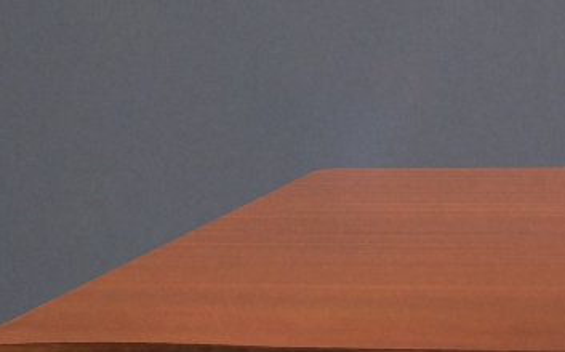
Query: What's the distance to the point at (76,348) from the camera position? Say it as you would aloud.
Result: Sixteen centimetres.
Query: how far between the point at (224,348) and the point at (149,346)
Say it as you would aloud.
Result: One centimetre.
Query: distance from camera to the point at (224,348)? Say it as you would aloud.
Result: Sixteen centimetres.
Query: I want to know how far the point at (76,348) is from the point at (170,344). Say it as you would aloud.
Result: One centimetre.
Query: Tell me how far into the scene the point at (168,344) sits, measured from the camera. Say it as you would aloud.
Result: Sixteen centimetres.
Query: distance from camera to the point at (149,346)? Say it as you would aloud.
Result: Sixteen centimetres.
